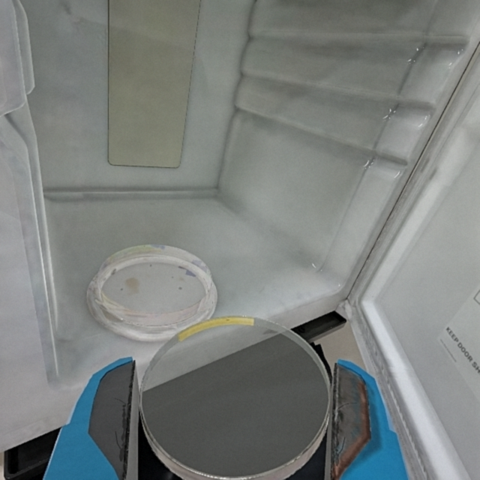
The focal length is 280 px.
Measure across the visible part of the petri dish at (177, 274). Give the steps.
Real span: about 10.1 cm
Edge pixels: (87, 293), (216, 293)
Span in pixels = 216 - 87 = 129 px
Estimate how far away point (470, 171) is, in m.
0.193
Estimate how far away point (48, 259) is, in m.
0.146
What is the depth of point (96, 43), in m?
0.299
